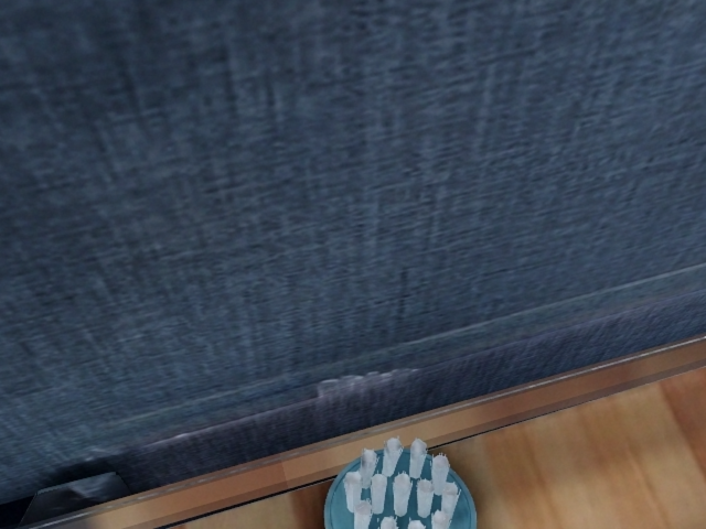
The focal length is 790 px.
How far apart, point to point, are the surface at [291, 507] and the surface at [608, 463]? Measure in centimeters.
About 9.5 cm apart.
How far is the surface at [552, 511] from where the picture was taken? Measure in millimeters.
It's roughly 229 mm from the lens.
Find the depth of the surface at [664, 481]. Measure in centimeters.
23.3 cm.
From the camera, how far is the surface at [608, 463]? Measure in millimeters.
Maybe 236 mm.
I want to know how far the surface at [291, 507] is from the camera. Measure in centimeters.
22.8 cm from the camera.
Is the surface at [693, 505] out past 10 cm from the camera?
yes
